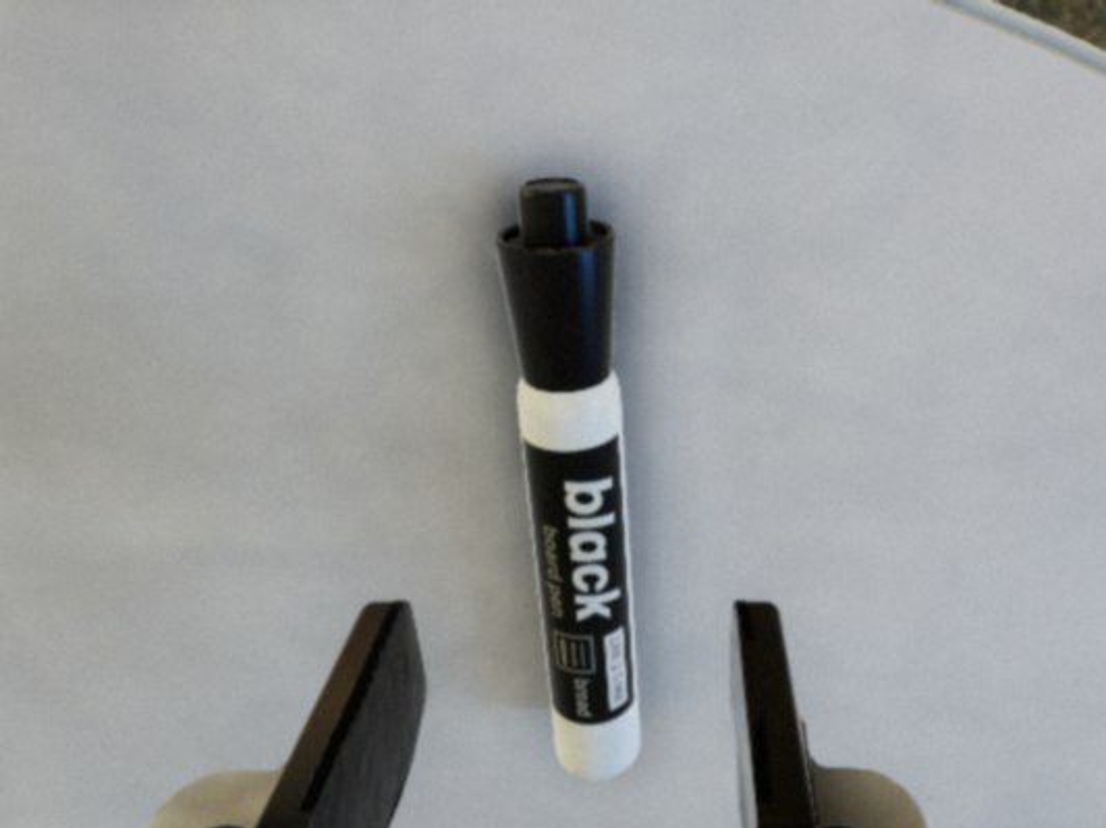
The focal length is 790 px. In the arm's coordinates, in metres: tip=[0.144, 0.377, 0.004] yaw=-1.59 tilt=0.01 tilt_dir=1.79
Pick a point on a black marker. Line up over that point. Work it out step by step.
Black marker: pixel (557, 472)
Going straight down, the gripper lands at: (588, 565)
Offset right in the picture ≈ -0.004 m
Offset up in the picture ≈ 0.019 m
Picture right, in the arm's axes = (cos(yaw), sin(yaw)) = (cos(-1.59), sin(-1.59)) = (-0.019, -1.000)
Picture up, in the arm's axes = (-sin(yaw), cos(yaw)) = (1.000, -0.019)
Move = offset right × picture right + offset up × picture up = -0.004 × (-0.019, -1.000) + 0.019 × (1.000, -0.019) = (0.019, 0.004) m
Goal = tip + move = (0.144, 0.377) + (0.019, 0.004) = (0.163, 0.381) m
Length of the move = √(0.019² + 0.004²) = 0.019 m
Lined up already (within 0.02 m)? 0.019 < 0.02, so yes
